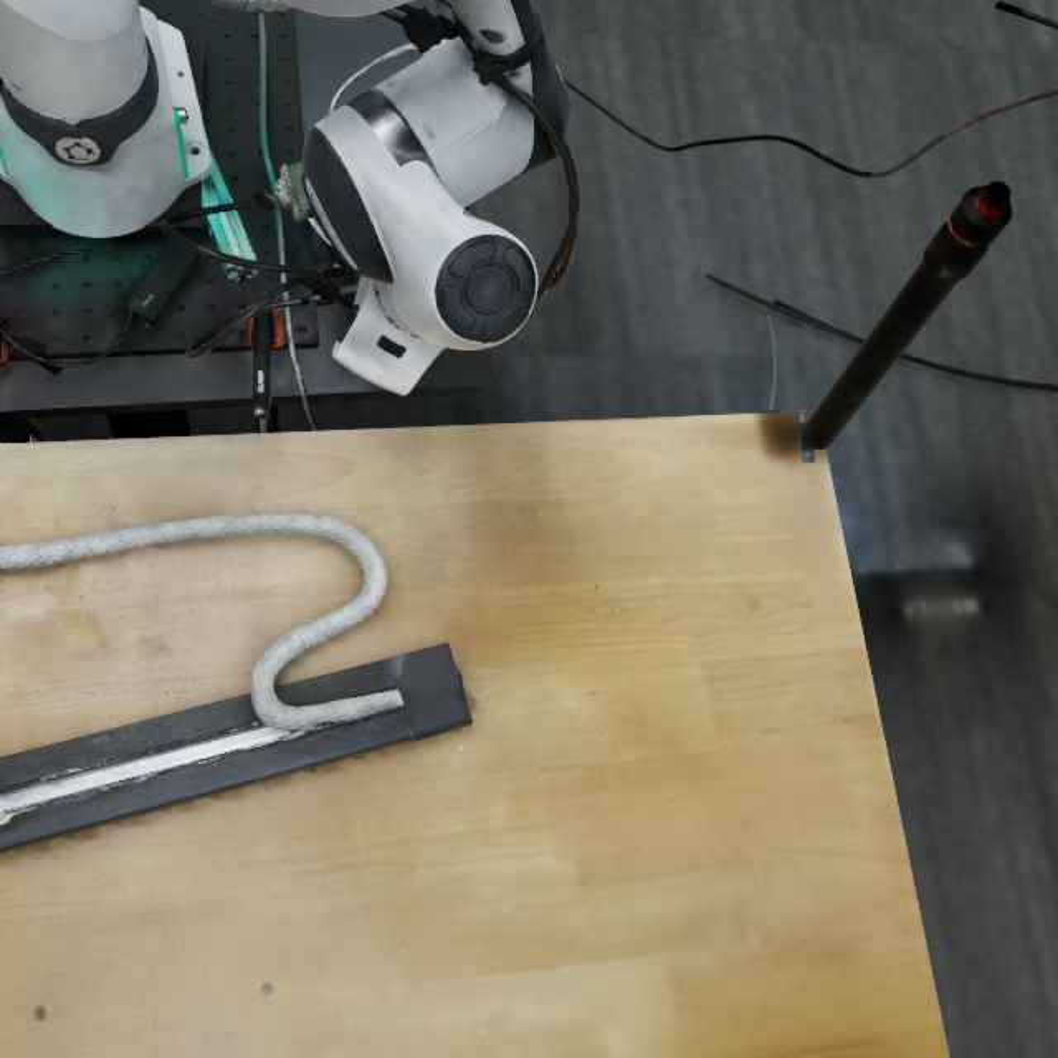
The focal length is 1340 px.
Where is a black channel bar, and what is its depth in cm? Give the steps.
Location: (57, 789)
Edge pixels: (214, 702), (238, 789)
Apparent span = √((238 − 214)² + (789 − 702)²) = 90 px
True span ≈ 7.1 cm
Depth = focal length × true span / apparent span = 1340 × 7.1 / 90 = 105.7 cm
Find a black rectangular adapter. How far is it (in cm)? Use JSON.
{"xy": [152, 286], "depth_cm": 113.1}
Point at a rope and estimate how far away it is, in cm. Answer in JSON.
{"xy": [275, 662], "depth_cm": 104.3}
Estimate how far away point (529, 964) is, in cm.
102.2
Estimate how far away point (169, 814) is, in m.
1.021
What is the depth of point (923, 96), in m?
2.318
